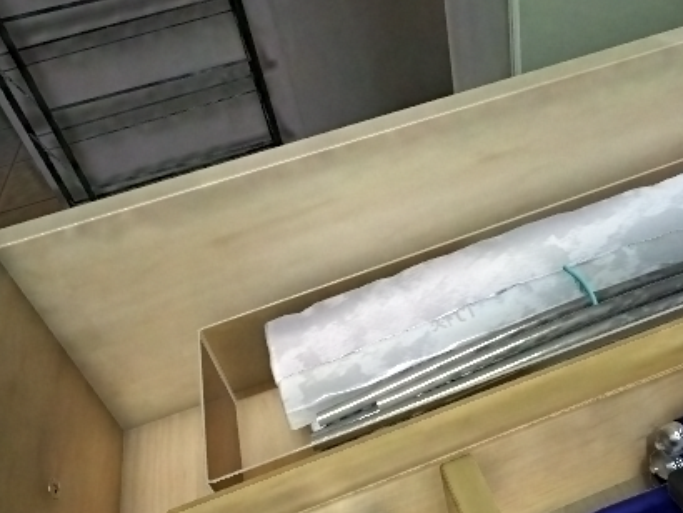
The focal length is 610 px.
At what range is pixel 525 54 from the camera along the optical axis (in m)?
0.281

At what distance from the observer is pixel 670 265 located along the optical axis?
23.0cm

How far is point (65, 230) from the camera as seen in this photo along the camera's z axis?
0.765 ft

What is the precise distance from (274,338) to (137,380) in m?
0.071

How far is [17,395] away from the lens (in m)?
0.218

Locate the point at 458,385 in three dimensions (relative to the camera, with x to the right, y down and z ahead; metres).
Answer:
(0.042, 0.046, 0.219)

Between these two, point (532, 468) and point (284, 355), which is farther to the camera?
point (284, 355)

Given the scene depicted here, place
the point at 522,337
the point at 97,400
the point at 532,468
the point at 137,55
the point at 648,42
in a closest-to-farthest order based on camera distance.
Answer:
the point at 532,468
the point at 522,337
the point at 648,42
the point at 97,400
the point at 137,55

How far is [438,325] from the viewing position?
0.242 metres

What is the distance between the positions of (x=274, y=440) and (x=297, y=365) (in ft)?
0.166

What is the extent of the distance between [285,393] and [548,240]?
12.8 centimetres

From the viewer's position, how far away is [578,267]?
245 millimetres

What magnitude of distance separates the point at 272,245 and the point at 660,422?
6.24 inches

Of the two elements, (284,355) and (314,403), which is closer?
(314,403)

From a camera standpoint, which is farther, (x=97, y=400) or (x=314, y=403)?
(x=97, y=400)

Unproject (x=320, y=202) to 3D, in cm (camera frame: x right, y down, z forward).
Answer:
(-0.8, -2.2, 25.1)

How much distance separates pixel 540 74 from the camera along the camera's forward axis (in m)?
0.247

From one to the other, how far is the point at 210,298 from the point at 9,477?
96 millimetres

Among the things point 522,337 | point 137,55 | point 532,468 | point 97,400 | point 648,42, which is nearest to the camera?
point 532,468

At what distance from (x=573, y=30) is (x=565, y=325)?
147mm

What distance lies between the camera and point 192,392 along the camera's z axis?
0.978 feet

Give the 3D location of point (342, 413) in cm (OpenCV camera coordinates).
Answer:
(0.1, 5.7, 22.5)

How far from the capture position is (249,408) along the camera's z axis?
0.973 feet
